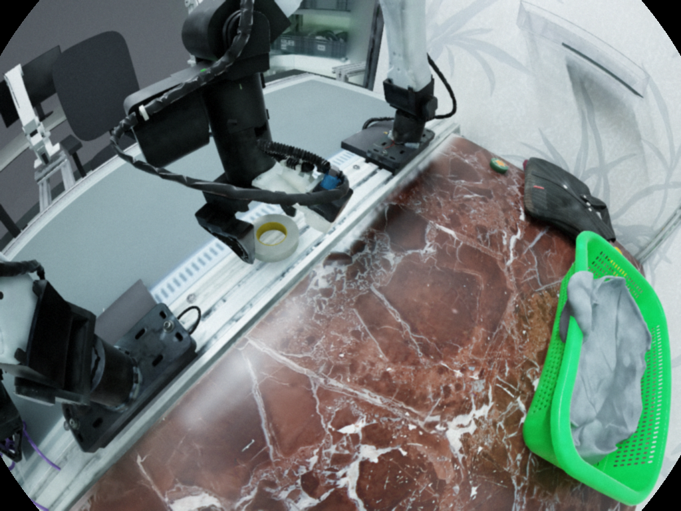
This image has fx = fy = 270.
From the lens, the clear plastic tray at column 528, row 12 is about 294 mm away.
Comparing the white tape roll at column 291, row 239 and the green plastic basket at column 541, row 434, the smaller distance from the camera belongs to the green plastic basket.
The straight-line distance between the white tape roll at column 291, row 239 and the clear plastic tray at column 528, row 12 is 647 mm.
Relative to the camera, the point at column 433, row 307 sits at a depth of 322 mm.
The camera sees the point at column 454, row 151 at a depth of 577 mm.
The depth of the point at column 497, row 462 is 203 mm.
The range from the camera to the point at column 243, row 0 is 116 mm.
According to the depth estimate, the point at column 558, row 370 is 215 mm from the camera.
